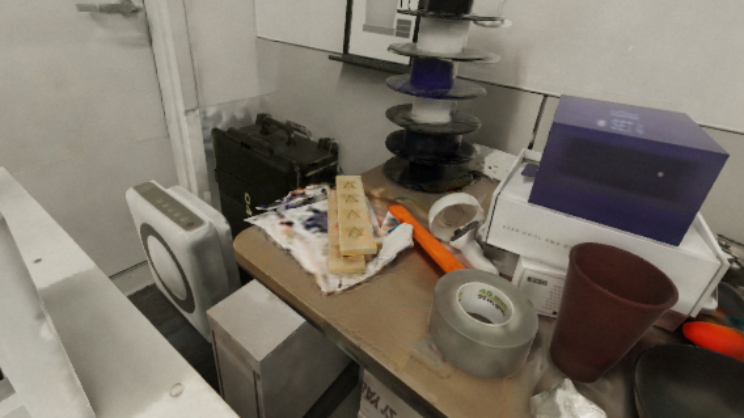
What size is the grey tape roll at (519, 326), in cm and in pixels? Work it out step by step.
Real span: about 12.3 cm
Edges: (465, 370), (497, 275)
Apparent span = sqrt((497 - 465)^2 + (370 - 275)^2) = 100 px
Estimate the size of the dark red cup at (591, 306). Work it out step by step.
Real span: about 14.2 cm
Edges: (548, 349), (642, 258)
Apparent span = sqrt((642 - 548)^2 + (349 - 258)^2) = 131 px
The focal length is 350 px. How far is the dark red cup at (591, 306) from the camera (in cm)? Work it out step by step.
Depth = focal length * real span / apparent span = 350 * 14.2 / 131 = 37.9 cm
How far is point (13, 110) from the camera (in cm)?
102.6
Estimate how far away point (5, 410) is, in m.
0.200
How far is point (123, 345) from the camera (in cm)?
30.3
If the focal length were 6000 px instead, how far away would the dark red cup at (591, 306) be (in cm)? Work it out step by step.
Depth = focal length * real span / apparent span = 6000 * 14.2 / 131 = 650.4 cm
